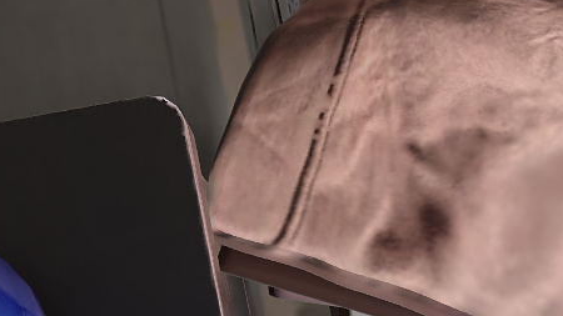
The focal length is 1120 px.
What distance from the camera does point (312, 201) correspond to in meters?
0.667

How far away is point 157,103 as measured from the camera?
53.6 cm

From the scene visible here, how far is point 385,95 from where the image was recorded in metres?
0.674

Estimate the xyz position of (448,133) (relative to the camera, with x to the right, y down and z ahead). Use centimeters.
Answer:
(9.8, -1.5, 65.5)

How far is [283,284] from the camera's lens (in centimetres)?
67.7

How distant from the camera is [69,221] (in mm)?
530

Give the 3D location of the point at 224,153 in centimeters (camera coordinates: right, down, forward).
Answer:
(-3.4, -0.3, 68.1)

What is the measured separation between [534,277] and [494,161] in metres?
0.070

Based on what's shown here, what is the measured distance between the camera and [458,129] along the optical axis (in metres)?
0.654

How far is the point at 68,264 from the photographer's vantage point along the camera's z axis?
1.731 ft

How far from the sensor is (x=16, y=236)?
53.0 centimetres

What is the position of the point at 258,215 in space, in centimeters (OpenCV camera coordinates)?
(-1.3, 3.4, 66.8)

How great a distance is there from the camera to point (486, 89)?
2.147 feet
